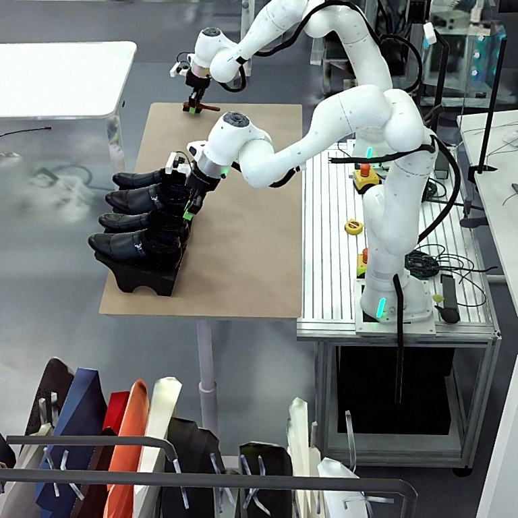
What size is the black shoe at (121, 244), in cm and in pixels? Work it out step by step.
Actual size ≈ 28.1 cm
Edge pixels: (87, 239), (182, 253)
Size in pixels = √((182 - 87)² + (253 - 239)²) = 96 px
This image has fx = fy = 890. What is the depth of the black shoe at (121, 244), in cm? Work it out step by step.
Depth = focal length · actual size / size in pixels = 890 · 28.1 / 96 = 260.5 cm
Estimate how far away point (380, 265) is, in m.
2.620
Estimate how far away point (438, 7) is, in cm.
471.3
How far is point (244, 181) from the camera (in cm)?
309.9
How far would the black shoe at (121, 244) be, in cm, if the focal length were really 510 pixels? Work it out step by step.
Depth = focal length · actual size / size in pixels = 510 · 28.1 / 96 = 149.3 cm
